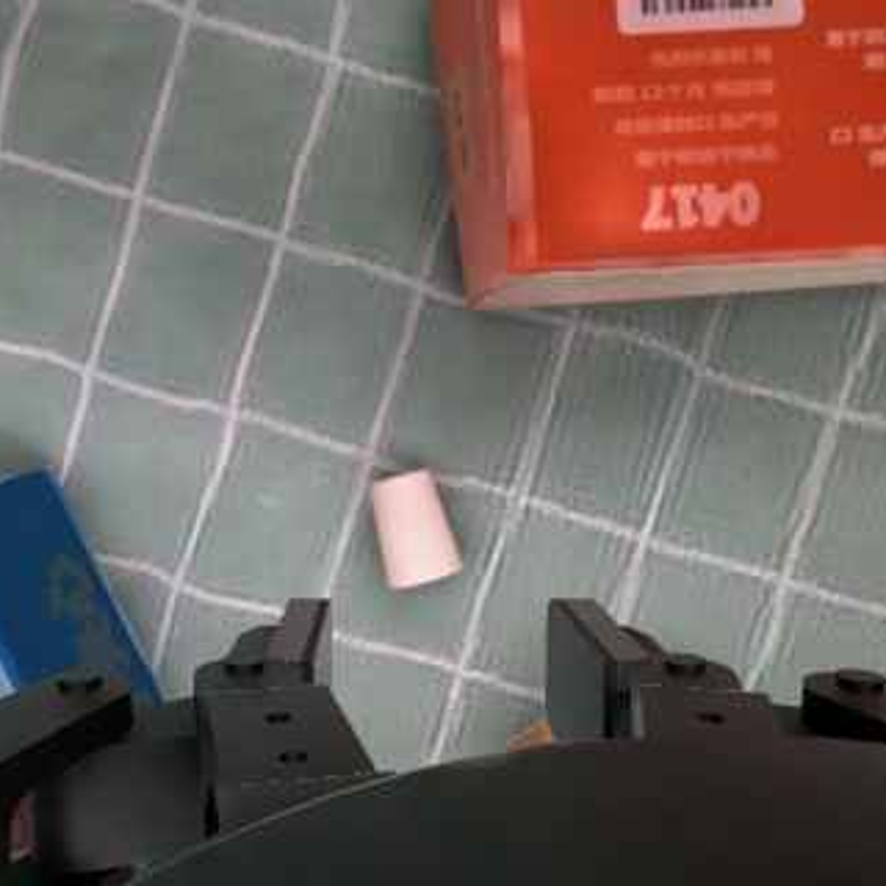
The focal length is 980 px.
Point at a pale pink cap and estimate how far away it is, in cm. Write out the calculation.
Pixel: (397, 513)
Edge pixels: (400, 476), (426, 580)
Span in pixels = √((426 − 400)² + (580 − 476)²) = 107 px
Real span ≈ 2.6 cm
Distance from the camera = focal length × real span / span in pixels = 980 × 2.6 / 107 = 23.8 cm
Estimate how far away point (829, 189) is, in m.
0.207
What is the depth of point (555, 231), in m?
0.208
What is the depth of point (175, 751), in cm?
11.0
